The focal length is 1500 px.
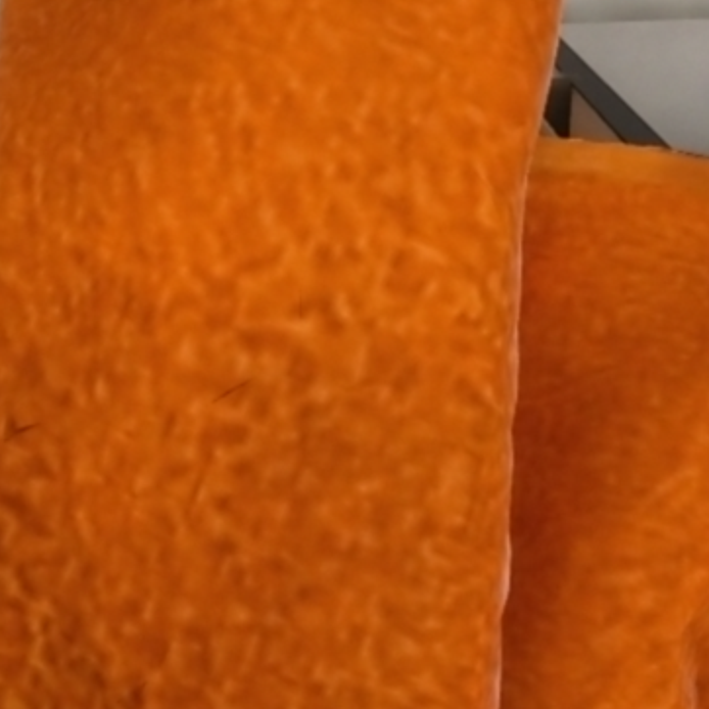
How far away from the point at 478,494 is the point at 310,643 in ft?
0.076

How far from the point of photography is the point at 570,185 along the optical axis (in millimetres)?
204

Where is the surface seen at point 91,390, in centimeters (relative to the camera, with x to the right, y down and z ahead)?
(-2.8, 0.4, 15.6)

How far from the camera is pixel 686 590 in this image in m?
0.185

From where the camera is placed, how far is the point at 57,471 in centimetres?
15.7

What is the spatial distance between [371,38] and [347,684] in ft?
0.214

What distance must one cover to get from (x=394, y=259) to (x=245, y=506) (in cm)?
2.9

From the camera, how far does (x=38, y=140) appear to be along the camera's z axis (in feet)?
0.545

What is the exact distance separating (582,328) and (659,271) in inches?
0.50

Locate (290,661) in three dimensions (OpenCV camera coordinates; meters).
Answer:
(-0.006, 0.031, 0.148)

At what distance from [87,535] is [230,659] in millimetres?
20

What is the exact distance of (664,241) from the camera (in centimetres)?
20.0

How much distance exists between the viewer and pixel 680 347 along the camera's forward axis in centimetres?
19.3

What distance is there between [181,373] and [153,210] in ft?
0.057

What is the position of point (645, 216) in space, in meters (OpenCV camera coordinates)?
(0.038, -0.018, 0.201)

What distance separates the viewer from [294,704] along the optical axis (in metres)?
0.149

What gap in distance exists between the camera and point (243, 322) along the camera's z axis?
0.152 m

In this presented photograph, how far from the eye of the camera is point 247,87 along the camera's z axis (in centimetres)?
15.5
